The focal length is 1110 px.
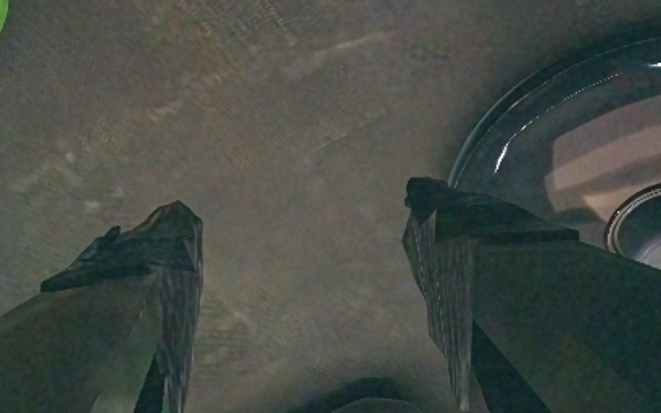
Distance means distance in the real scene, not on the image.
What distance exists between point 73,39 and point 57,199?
5.2 cm

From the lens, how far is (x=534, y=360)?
0.105m

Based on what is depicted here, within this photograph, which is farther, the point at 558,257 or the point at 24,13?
the point at 24,13

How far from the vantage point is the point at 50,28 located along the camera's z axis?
0.263 metres

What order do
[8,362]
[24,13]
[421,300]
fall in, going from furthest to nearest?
[421,300] > [24,13] > [8,362]

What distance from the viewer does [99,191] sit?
29.8cm

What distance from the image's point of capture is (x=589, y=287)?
0.104 metres

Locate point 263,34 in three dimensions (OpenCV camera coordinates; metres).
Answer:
(-0.016, -0.042, 0.270)

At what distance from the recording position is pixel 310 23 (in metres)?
0.269

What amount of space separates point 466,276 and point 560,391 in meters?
0.026

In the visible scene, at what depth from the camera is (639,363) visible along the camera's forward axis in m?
0.086

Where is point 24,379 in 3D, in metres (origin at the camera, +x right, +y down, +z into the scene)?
(-0.025, 0.014, 0.091)

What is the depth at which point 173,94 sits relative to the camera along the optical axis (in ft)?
0.917

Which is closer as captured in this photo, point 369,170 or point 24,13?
point 24,13

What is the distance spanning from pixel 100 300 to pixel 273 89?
0.573ft

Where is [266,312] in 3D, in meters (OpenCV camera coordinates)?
(-0.019, 0.032, 0.336)

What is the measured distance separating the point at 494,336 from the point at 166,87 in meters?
0.176

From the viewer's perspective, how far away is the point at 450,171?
30.5cm

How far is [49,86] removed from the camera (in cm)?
27.4

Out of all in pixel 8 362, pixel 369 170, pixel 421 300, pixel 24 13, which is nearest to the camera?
pixel 8 362

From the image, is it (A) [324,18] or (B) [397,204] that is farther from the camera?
(B) [397,204]

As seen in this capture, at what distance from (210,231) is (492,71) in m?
0.090

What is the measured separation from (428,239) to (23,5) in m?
0.158
